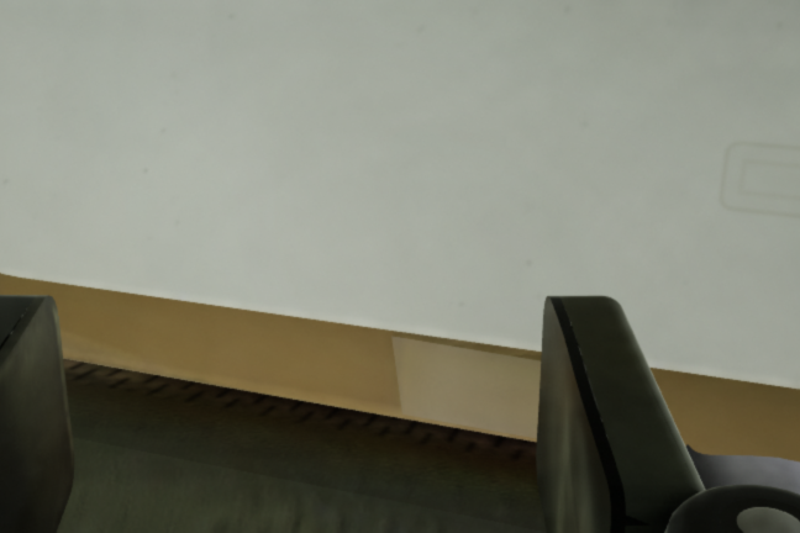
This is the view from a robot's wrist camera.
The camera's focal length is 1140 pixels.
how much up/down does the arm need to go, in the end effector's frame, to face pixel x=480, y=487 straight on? Down 165 mm
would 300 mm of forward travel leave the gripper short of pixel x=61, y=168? No
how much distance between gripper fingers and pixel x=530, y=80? 199 mm
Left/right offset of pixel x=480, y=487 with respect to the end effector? Right 43 mm
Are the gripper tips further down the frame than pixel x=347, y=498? No
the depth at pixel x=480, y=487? 401 mm
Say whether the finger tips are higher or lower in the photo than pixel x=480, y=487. Higher
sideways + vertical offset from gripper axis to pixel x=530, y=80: Right 47 mm, down 10 mm
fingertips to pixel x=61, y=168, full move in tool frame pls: Left 89 mm, down 45 mm, forward 229 mm
